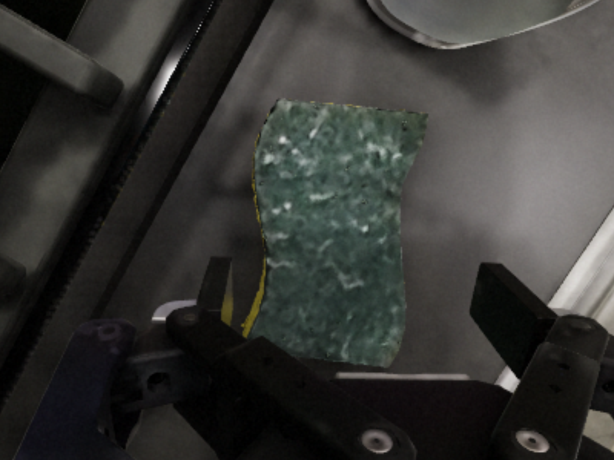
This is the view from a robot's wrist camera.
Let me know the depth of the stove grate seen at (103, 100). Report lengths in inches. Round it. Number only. 4
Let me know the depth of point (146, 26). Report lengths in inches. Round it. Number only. 5
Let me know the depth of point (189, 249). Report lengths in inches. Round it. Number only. 8
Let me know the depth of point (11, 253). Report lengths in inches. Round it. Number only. 5
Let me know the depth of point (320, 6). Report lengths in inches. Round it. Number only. 8
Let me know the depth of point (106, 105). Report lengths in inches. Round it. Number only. 5
